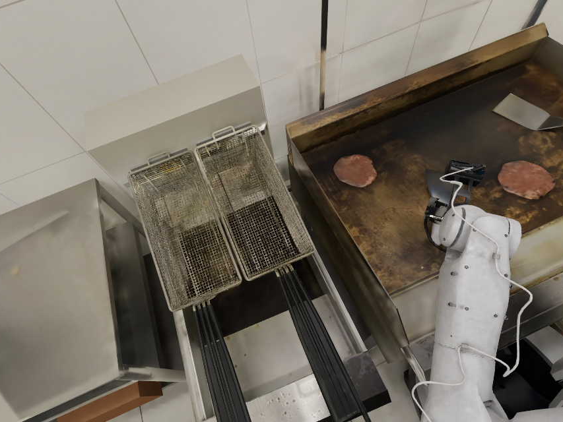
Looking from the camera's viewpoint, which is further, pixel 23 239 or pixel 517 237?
pixel 23 239

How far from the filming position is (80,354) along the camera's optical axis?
76.3 centimetres

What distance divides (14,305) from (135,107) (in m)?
0.695

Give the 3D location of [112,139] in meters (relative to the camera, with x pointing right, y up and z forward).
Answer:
(-0.368, 0.156, 0.642)

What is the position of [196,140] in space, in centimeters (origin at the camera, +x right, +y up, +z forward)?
(-20.8, 17.3, 72.8)

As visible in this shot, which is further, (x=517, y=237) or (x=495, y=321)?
(x=517, y=237)

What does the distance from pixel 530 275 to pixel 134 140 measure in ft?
3.245

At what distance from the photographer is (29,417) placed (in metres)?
0.710

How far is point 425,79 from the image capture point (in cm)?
97.9

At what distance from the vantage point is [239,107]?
700 mm

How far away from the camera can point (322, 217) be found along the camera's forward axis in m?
0.951

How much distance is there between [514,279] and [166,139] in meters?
0.901

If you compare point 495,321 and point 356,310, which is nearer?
point 495,321

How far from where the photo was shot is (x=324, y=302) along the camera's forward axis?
81.9 cm

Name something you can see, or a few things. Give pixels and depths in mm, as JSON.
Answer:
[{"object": "wire fryer basket", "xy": [350, 404], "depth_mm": 470}, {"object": "larger pink raw burger patty", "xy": [536, 179], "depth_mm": 866}, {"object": "smaller pink raw burger patty", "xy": [359, 170], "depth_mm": 934}, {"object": "white handled metal spatula", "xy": [519, 115], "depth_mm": 988}]

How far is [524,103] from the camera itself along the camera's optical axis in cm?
100.9

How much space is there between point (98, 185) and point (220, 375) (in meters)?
0.871

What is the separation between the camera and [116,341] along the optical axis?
2.557ft
